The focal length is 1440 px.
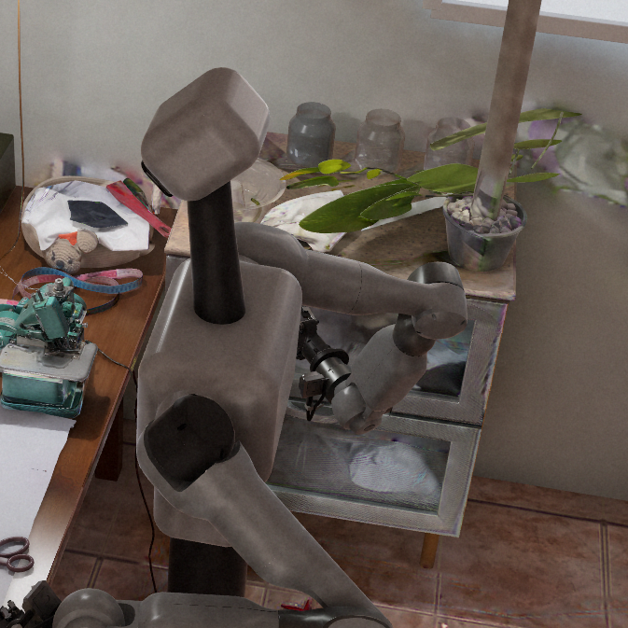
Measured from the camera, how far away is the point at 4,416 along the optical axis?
2.73m

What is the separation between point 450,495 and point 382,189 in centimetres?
71.8

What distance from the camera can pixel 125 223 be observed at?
3107mm

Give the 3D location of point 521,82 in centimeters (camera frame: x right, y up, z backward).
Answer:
(38.9, 43.5, -271.4)

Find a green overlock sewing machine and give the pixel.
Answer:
[52,368]

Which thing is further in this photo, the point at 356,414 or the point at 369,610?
the point at 356,414

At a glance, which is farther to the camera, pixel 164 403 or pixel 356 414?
pixel 356 414

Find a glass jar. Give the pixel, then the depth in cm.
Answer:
(374, 138), 314.5 cm

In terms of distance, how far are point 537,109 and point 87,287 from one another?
1060 mm

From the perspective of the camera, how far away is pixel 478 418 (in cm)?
308.9

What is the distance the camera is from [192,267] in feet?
6.60

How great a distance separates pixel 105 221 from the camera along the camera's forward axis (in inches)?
122.17

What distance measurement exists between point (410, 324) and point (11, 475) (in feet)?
2.58

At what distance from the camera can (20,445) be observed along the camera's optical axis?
2.68 m

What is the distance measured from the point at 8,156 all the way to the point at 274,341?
145.1 cm

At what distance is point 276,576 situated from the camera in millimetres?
1893

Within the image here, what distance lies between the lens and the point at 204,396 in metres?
1.93

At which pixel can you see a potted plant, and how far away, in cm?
(475, 235), 285.9 cm

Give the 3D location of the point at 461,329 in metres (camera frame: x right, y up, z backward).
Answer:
(0.241, -0.026, -2.382)

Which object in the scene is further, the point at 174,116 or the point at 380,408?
the point at 380,408
